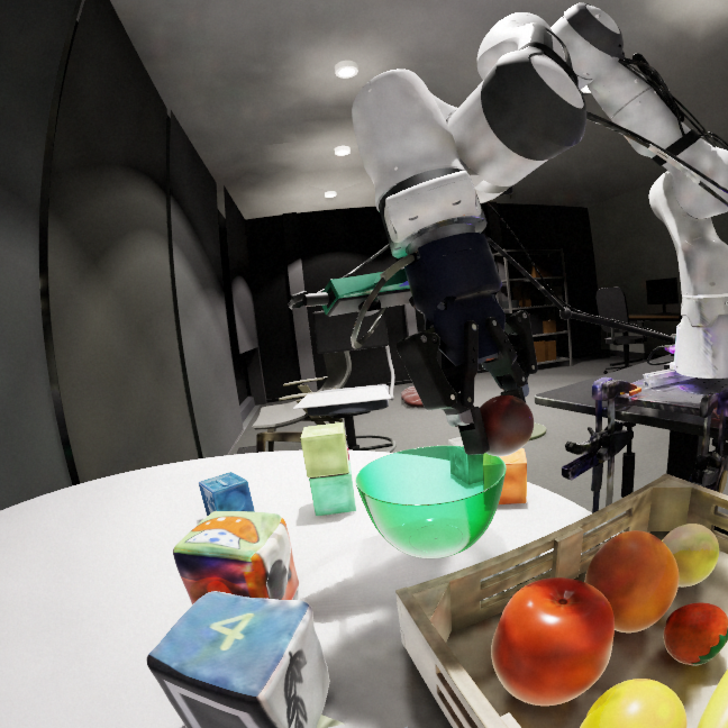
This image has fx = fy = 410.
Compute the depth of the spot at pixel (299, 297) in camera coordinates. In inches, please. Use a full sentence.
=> From the look of it, the spot at pixel (299, 297) is 13.8 inches from the camera.
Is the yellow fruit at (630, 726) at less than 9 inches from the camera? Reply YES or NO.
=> YES
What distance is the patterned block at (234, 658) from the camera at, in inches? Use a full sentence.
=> The depth of the patterned block at (234, 658) is 6.5 inches.
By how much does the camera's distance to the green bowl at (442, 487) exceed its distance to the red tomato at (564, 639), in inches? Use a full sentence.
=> Behind the red tomato at (564, 639), at a greater camera distance, sits the green bowl at (442, 487), by 11.9 inches.
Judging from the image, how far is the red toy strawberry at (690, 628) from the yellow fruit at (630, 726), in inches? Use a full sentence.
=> Measured point to point, the red toy strawberry at (690, 628) and the yellow fruit at (630, 726) are 3.9 inches apart.
